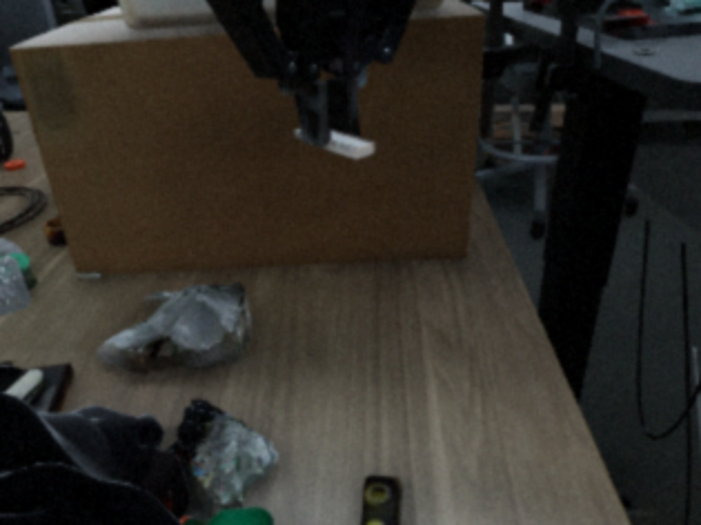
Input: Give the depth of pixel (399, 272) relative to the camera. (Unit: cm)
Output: 65.9 cm
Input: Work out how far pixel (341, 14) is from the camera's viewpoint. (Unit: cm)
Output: 30.9 cm
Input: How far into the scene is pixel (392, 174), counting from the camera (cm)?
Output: 62.5 cm
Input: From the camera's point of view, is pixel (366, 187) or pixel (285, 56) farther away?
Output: Pixel (366, 187)
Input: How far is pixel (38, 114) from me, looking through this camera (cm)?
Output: 57.3 cm
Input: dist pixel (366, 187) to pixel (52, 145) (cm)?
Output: 33.5 cm
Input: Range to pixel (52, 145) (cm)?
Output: 59.0 cm
